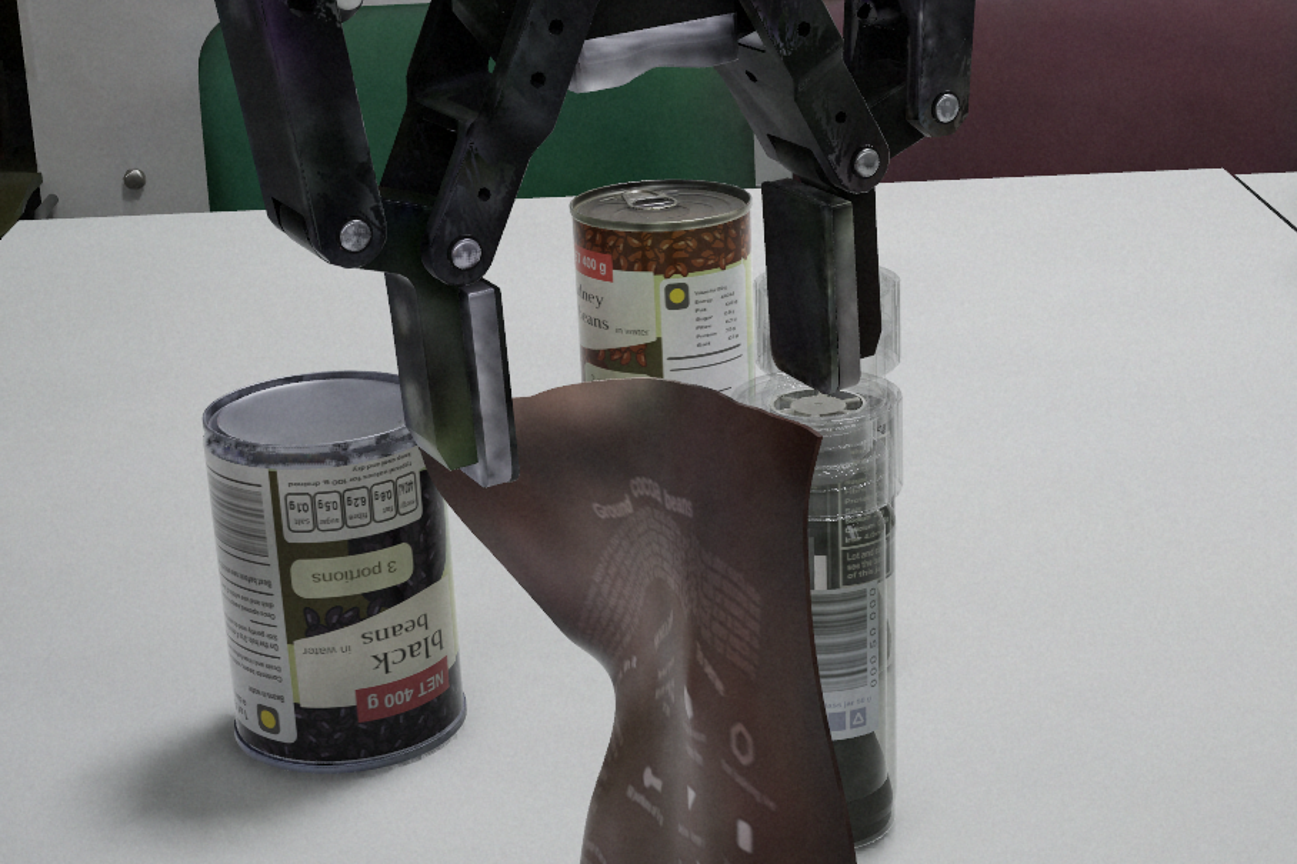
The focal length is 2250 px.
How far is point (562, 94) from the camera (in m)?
0.364
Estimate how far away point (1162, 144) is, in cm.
193.2
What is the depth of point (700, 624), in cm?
40.5
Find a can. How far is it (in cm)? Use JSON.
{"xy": [297, 589], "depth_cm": 67.4}
